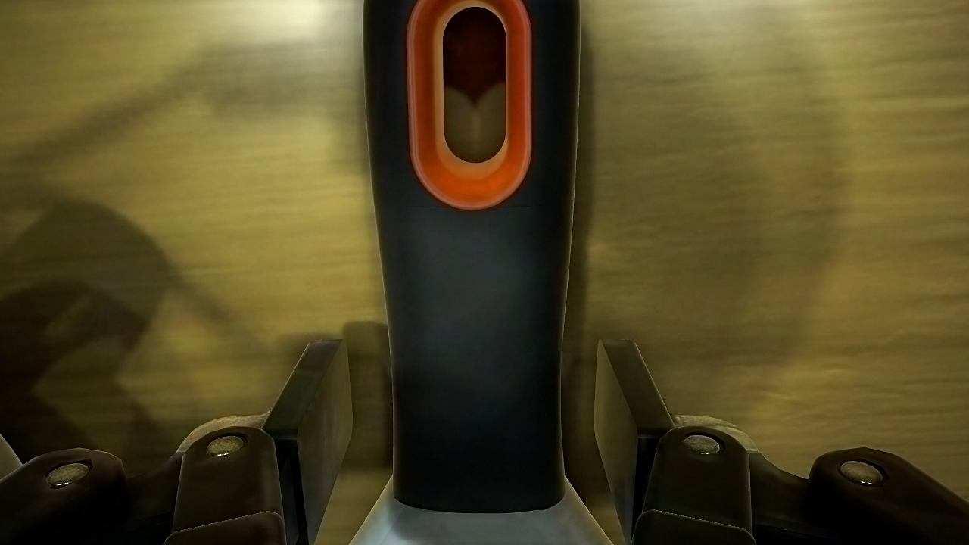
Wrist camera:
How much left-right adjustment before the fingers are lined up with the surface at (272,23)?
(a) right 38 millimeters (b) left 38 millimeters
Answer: (b)
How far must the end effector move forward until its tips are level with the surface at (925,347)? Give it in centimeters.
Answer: 0.7 centimeters
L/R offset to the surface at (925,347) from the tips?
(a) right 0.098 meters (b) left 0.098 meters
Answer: (a)
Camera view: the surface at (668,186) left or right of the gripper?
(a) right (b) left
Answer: (a)
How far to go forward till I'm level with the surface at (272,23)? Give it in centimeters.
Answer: 0.9 centimeters
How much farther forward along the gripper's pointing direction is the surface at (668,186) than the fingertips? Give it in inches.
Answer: 0.3 inches
